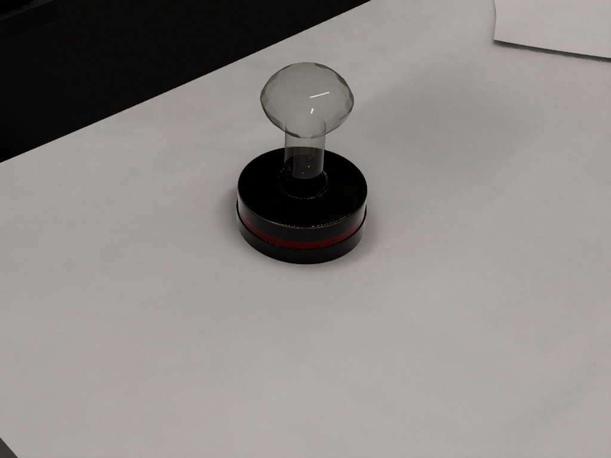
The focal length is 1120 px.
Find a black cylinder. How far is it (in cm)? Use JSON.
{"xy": [346, 246], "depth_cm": 44.8}
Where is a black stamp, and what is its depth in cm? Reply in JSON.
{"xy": [283, 186], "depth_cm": 44.5}
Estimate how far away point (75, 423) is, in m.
0.375
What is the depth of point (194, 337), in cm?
41.1
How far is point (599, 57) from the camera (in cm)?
57.3
